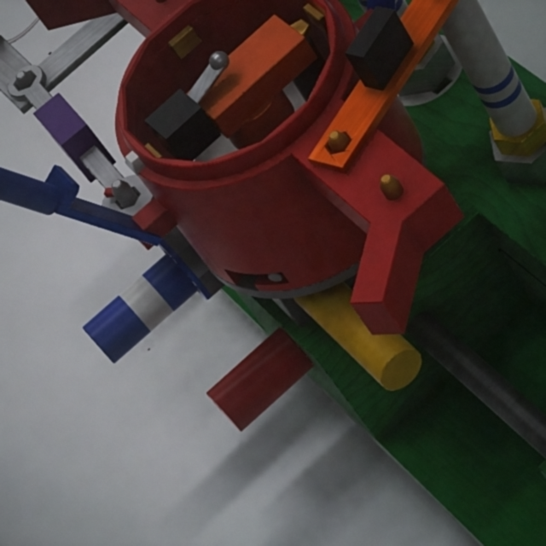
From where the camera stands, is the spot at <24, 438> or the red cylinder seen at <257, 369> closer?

the red cylinder seen at <257, 369>

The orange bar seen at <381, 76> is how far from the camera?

61.4 cm

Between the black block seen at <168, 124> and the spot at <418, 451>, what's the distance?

14.7 cm

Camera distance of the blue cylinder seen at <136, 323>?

70.2 cm

